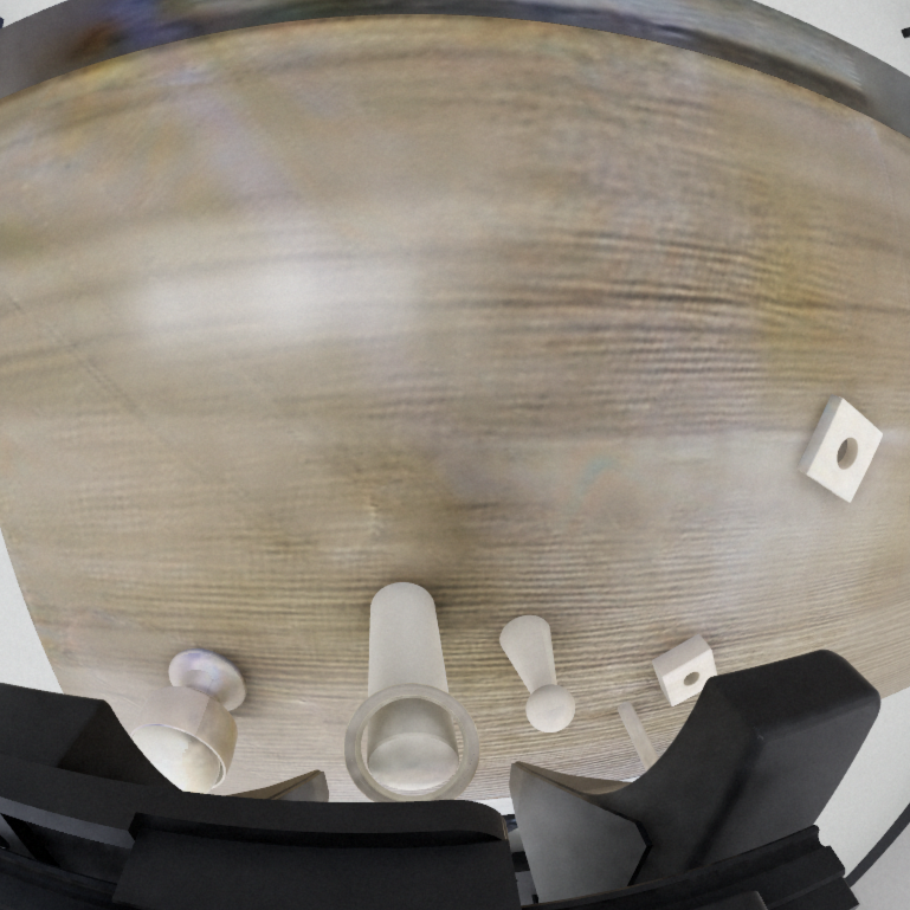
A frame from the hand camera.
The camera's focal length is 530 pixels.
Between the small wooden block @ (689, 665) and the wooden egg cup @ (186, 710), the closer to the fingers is the wooden egg cup.
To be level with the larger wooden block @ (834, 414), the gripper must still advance 9 centimetres.
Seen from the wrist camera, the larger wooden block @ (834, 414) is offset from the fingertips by 21 centimetres right.
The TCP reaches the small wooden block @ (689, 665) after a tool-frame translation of 14 centimetres right, 4 centimetres down and 9 centimetres forward.
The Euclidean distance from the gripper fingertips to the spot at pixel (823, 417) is 24 centimetres.
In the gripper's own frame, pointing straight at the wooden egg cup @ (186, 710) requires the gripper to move down.
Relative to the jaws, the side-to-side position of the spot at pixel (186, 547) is 10 centimetres left.
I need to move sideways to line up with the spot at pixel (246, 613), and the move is 8 centimetres left.
